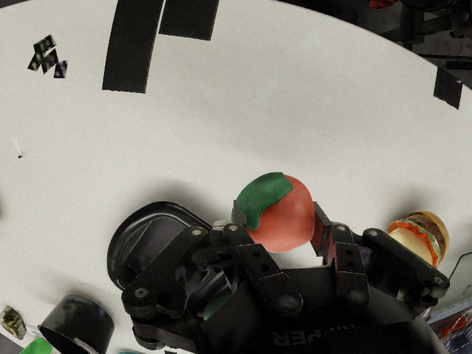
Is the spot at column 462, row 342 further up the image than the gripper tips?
no
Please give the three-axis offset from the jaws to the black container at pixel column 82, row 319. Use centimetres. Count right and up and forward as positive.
-24.3, -20.8, +3.9
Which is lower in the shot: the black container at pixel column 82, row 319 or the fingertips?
the black container at pixel column 82, row 319
